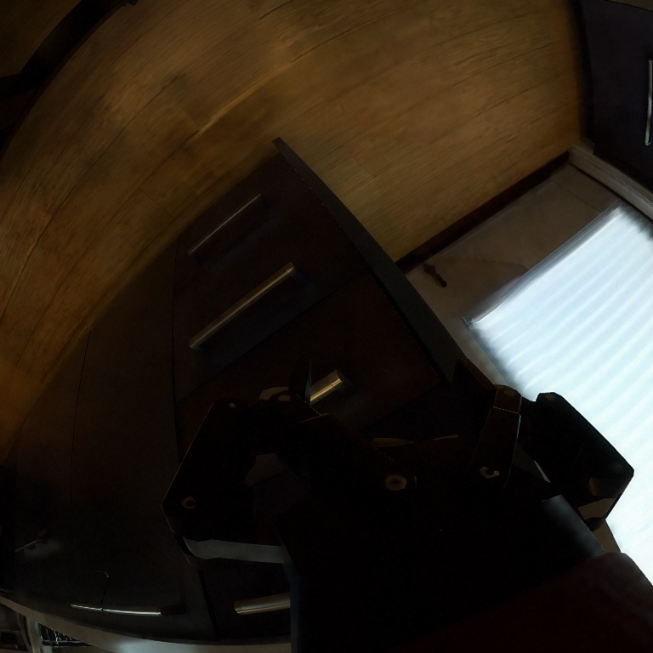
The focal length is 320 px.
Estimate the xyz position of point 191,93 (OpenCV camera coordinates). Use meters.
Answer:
(-0.304, -0.527, 0.545)

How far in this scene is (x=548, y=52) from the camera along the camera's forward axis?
0.625 m

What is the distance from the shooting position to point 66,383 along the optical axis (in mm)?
722

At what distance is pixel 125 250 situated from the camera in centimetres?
75.9

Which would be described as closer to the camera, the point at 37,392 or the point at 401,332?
the point at 401,332

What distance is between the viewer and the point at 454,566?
3.1cm

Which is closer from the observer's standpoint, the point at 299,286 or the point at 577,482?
the point at 577,482

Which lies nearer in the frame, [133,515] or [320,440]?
[320,440]

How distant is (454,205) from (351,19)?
2.377ft

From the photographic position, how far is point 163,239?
30.95 inches

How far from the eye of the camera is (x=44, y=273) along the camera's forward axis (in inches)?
26.83

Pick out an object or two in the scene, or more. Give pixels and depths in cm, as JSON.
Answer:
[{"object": "cabinet door", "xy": [59, 493], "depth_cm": 49.0}, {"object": "lowest drawer", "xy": [229, 218], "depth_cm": 51.1}]

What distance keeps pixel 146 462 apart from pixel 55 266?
71.8 cm

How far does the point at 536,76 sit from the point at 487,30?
0.938ft

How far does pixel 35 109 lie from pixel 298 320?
2.638 feet

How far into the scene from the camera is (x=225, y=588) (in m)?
0.237

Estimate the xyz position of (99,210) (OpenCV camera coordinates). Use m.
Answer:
(-0.588, -0.301, 0.649)

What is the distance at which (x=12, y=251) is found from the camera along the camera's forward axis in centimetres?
58.4
